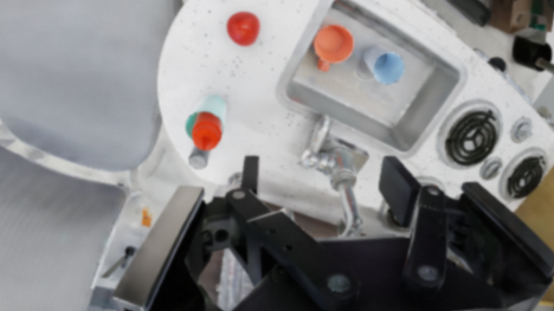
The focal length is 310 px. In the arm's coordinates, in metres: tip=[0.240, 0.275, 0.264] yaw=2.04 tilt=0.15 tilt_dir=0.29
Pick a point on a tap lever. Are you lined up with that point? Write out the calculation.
Tap lever: at (319, 135)
Spot straight below the gripper: (293, 49)
Offset right in the picture ≈ 0.037 m
Offset up in the picture ≈ -0.108 m
Picture right, in the arm's axes = (cos(yaw), sin(yaw)) = (cos(2.04), sin(2.04)) = (-0.452, 0.892)
Picture up, in the arm's axes = (-sin(yaw), cos(yaw)) = (-0.892, -0.452)
Move = offset right × picture right + offset up × picture up = 0.037 × (-0.452, 0.892) + (-0.108) × (-0.892, -0.452) = (0.080, 0.082) m
Goal = tip + move = (0.240, 0.275) + (0.080, 0.082) = (0.320, 0.357) m
Distance to move = √(0.080² + 0.082²) = 0.115 m
Lined up (within 0.02 m)? 0.115 ≥ 0.02, so no
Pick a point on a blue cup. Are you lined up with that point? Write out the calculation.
Blue cup: at (391, 67)
Spot straight below the gripper: (293, 49)
Offset right in the picture ≈ 0.151 m
Offset up in the picture ≈ -0.029 m
Picture right, in the arm's axes = (cos(yaw), sin(yaw)) = (cos(2.04), sin(2.04)) = (-0.452, 0.892)
Picture up, in the arm's axes = (-sin(yaw), cos(yaw)) = (-0.892, -0.452)
Move = offset right × picture right + offset up × picture up = 0.151 × (-0.452, 0.892) + (-0.029) × (-0.892, -0.452) = (-0.042, 0.148) m
Goal = tip + move = (0.240, 0.275) + (-0.042, 0.148) = (0.198, 0.423) m
Distance to move = √((-0.042)² + 0.148²) = 0.154 m
Lined up (within 0.02 m)? 0.154 ≥ 0.02, so no
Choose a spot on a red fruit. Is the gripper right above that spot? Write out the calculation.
Red fruit: at (240, 23)
Spot straight below the gripper: (293, 49)
Offset right in the picture ≈ -0.063 m
Offset up in the picture ≈ 0.040 m
Picture right, in the arm's axes = (cos(yaw), sin(yaw)) = (cos(2.04), sin(2.04)) = (-0.452, 0.892)
Picture up, in the arm's axes = (-sin(yaw), cos(yaw)) = (-0.892, -0.452)
Move = offset right × picture right + offset up × picture up = -0.063 × (-0.452, 0.892) + 0.040 × (-0.892, -0.452) = (-0.007, -0.074) m
Goal = tip + move = (0.240, 0.275) + (-0.007, -0.074) = (0.233, 0.201) m
Distance to move = √((-0.007)² + (-0.074)²) = 0.074 m
Lined up (within 0.02 m)? 0.074 ≥ 0.02, so no
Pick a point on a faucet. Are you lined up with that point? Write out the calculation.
Faucet: at (352, 225)
Spot straight below the gripper: (293, 49)
Offset right in the picture ≈ 0.064 m
Offset up in the picture ≈ -0.152 m
Picture right, in the arm's axes = (cos(yaw), sin(yaw)) = (cos(2.04), sin(2.04)) = (-0.452, 0.892)
Picture up, in the arm's axes = (-sin(yaw), cos(yaw)) = (-0.892, -0.452)
Move = offset right × picture right + offset up × picture up = 0.064 × (-0.452, 0.892) + (-0.152) × (-0.892, -0.452) = (0.107, 0.126) m
Goal = tip + move = (0.240, 0.275) + (0.107, 0.126) = (0.347, 0.401) m
Distance to move = √(0.107² + 0.126²) = 0.165 m
Lined up (within 0.02 m)? 0.165 ≥ 0.02, so no
